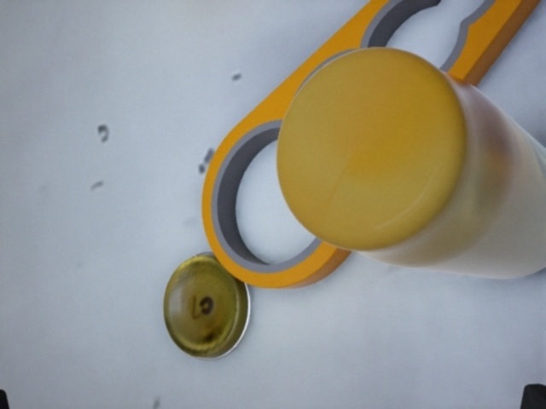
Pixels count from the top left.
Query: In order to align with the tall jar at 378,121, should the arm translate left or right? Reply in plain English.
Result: The side of the gripper that the tall jar at 378,121 is on is the right.
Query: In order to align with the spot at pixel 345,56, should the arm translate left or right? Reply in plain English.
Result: The side of the gripper that the spot at pixel 345,56 is on is the right.
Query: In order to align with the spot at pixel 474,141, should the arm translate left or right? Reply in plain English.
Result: The side of the gripper that the spot at pixel 474,141 is on is the right.
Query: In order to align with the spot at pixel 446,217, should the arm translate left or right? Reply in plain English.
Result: The side of the gripper that the spot at pixel 446,217 is on is the right.
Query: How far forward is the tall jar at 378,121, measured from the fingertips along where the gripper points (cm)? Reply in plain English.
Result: Moving straight along its axis, the tool tip reaches the level of the tall jar at 378,121 after 6 centimeters.
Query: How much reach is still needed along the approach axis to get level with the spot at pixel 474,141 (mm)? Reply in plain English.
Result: Measured along the approach axis, the fingertips are short of the spot at pixel 474,141 by 57 millimeters.
